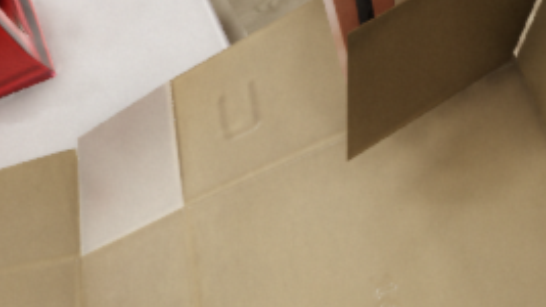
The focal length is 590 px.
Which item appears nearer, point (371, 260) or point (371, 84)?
point (371, 84)

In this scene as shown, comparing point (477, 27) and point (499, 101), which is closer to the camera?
point (477, 27)

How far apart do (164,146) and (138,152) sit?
2.0 cm

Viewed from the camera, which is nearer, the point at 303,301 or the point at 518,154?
the point at 518,154

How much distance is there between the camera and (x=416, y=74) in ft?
0.573

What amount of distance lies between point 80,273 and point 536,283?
22.4 centimetres

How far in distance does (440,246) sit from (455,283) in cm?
1.4

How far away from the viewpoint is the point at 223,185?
269mm

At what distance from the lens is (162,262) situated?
277 mm

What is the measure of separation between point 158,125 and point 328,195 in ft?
0.363

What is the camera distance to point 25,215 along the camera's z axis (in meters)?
0.329

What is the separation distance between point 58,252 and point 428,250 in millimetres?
202

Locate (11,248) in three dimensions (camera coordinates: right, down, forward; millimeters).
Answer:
(-140, 51, 321)

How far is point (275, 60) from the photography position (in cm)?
27.4

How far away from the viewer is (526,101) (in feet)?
0.667

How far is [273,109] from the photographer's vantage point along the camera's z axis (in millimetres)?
266

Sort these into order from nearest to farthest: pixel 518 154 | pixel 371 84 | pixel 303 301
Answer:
pixel 371 84 → pixel 518 154 → pixel 303 301

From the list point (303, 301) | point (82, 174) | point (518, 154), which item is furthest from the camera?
point (82, 174)

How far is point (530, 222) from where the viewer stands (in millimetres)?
191

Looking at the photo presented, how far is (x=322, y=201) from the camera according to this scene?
0.780ft

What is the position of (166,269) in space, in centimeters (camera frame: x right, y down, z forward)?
(-4.9, 5.3, 27.5)

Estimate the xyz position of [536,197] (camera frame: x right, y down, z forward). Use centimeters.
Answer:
(8.8, 1.5, 19.2)

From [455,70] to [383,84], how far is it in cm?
3.5
